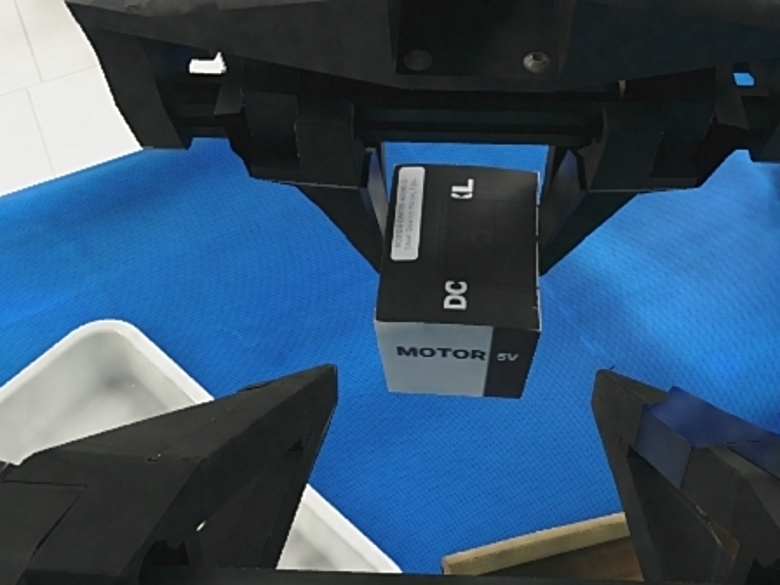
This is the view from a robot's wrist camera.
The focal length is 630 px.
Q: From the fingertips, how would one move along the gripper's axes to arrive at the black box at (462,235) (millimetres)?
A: 1 millimeter left, 25 millimeters up, 43 millimeters forward
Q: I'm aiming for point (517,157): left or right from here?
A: right
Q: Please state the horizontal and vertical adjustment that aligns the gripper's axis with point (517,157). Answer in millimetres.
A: 43 millimeters right, 48 millimeters down
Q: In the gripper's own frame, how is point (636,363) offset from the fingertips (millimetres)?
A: 125 millimeters right, 159 millimeters down, 263 millimeters forward
